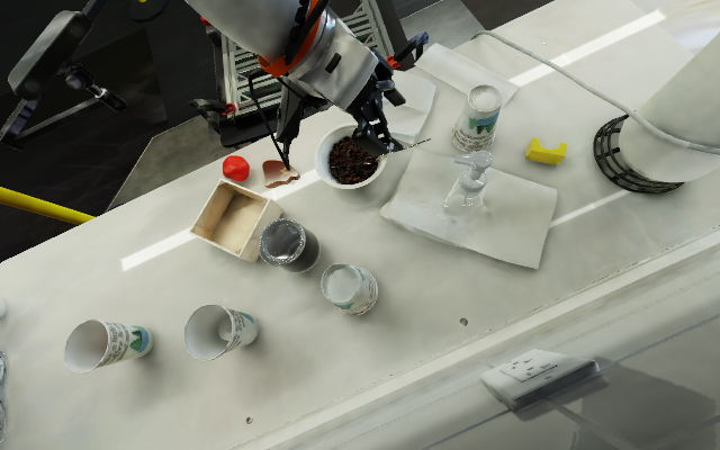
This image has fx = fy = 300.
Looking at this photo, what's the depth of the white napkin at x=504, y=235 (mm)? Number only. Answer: 560
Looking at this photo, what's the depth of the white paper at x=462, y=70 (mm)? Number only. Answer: 691
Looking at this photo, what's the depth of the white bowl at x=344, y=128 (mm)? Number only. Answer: 642
